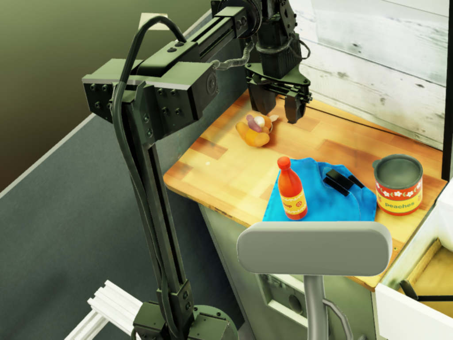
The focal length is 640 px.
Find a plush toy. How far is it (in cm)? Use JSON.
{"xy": [259, 125], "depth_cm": 100.0}
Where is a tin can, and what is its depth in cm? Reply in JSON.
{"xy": [389, 203], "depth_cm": 84.9}
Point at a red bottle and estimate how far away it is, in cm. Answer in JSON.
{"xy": [297, 205], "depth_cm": 85.7}
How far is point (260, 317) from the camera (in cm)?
119.7
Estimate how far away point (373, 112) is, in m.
0.976
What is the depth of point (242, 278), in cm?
111.9
